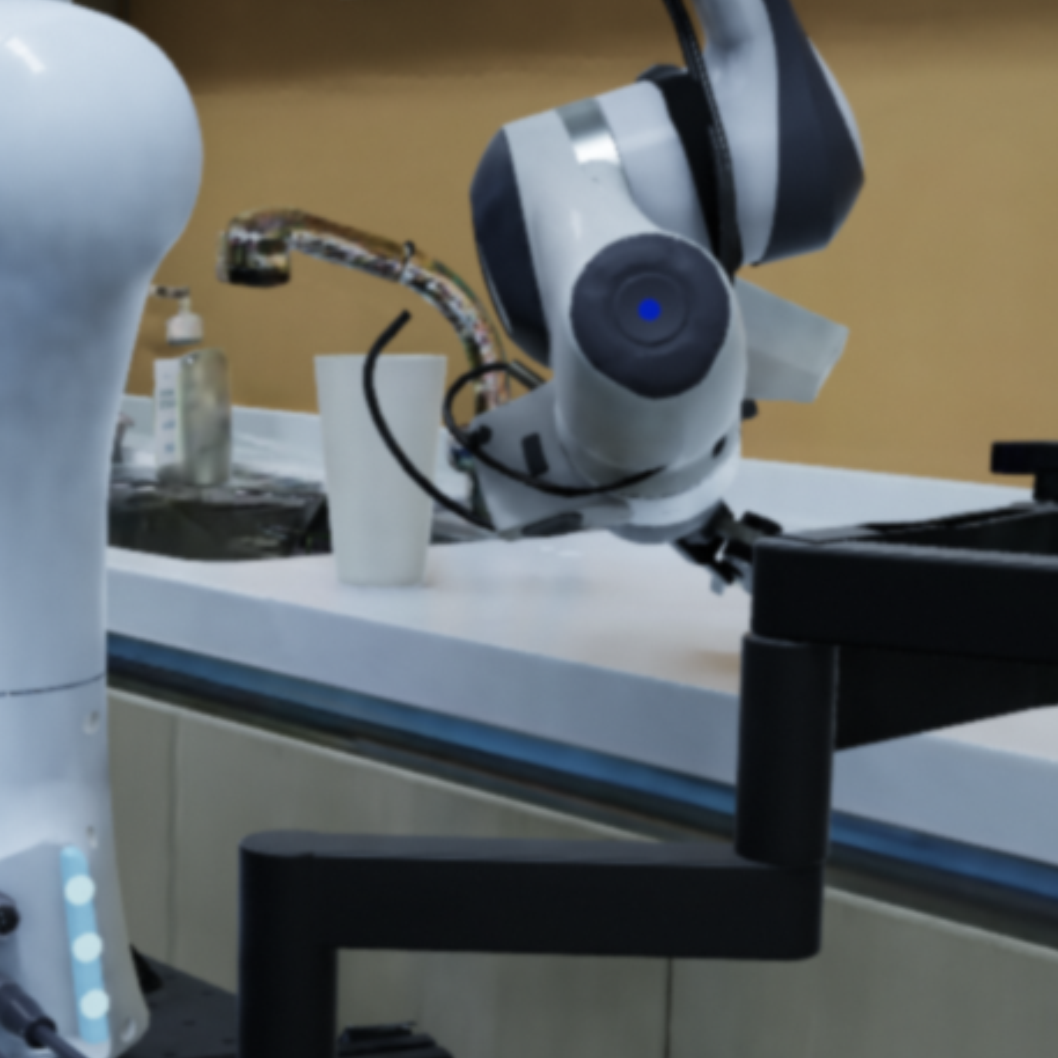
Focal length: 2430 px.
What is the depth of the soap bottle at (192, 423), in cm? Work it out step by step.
Physical size ≈ 12.7 cm
Opposite edges: (190, 351), (195, 483)
Size in pixels = sqrt((195 - 190)^2 + (483 - 351)^2) = 132 px
Depth = focal length * physical size / size in pixels = 2430 * 12.7 / 132 = 233.8 cm
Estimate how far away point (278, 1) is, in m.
2.490
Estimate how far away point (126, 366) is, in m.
0.894
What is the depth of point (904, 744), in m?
1.153
